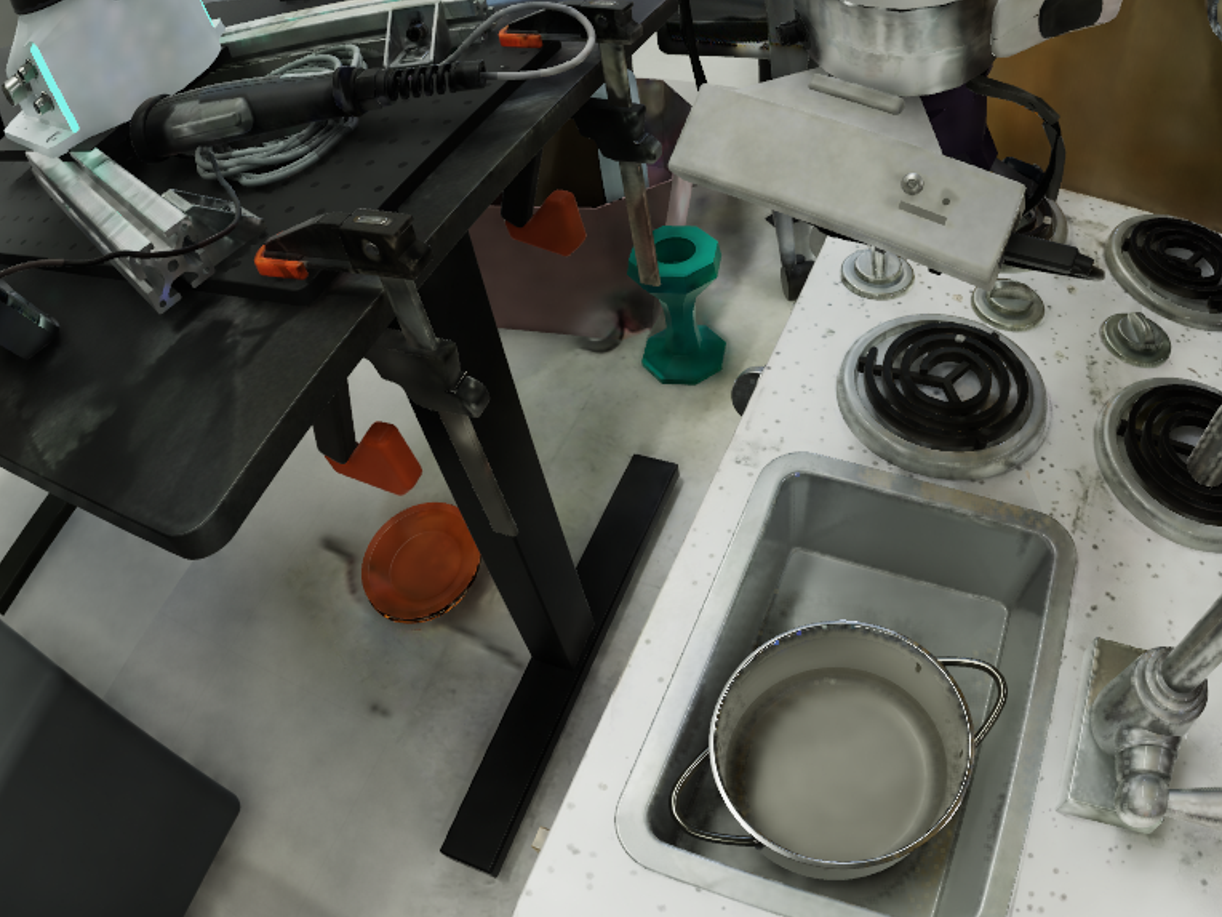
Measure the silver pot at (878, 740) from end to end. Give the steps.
Actual size ~ 12.9 cm
Edges: (715, 706), (965, 793)
Apparent size = sqrt((965 - 715)**2 + (793 - 706)**2) = 265 px
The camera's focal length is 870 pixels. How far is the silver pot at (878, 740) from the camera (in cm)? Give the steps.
Depth = focal length * actual size / apparent size = 870 * 12.9 / 265 = 42.4 cm
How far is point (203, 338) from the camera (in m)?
0.394
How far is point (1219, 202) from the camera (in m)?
0.619
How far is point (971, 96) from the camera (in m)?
0.318
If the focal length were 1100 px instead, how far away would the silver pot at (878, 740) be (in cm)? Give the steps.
Depth = focal length * actual size / apparent size = 1100 * 12.9 / 265 = 53.5 cm
